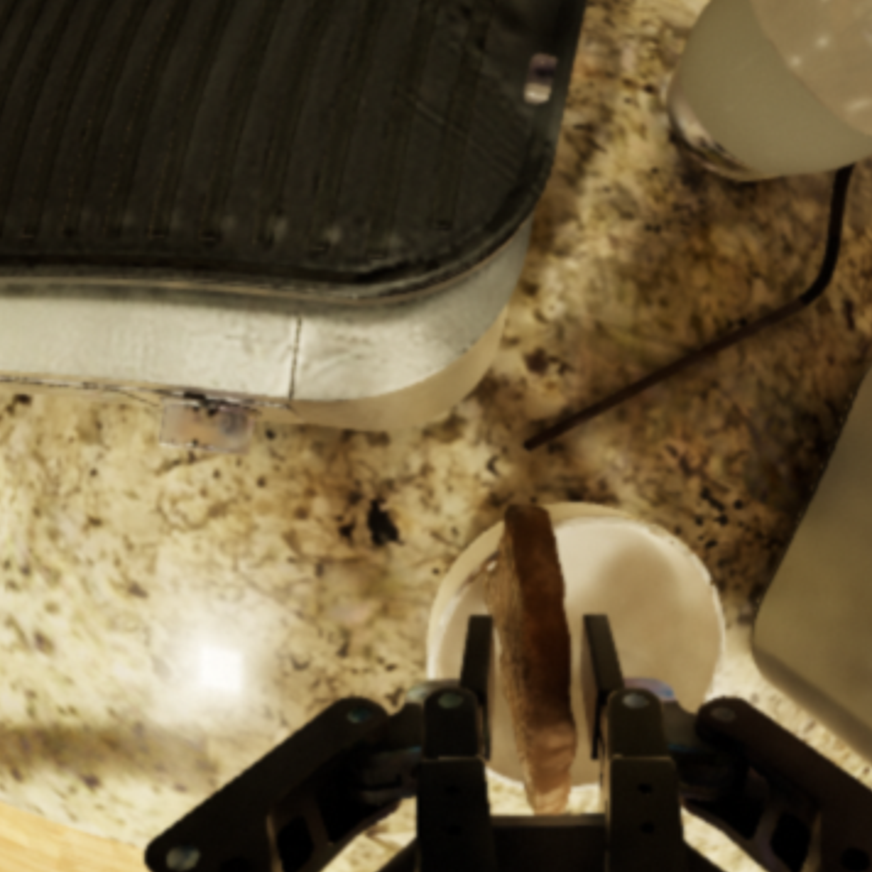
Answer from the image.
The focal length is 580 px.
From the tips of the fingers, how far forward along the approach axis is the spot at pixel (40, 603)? Depth-wise, along the approach, the spot at pixel (40, 603) lies in front of the fingers by 36 millimeters.
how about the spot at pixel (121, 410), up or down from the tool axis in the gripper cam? In my own camera frame, to point at the spot at pixel (121, 410) I have to go up.
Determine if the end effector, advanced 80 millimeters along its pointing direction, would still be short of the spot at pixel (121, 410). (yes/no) no
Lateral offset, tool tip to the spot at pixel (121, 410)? The lateral shift required before the jaws line up with the spot at pixel (121, 410) is 168 millimeters left.
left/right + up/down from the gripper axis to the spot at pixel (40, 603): The alignment correction needed for the spot at pixel (40, 603) in the gripper frame is 227 millimeters left and 15 millimeters down.
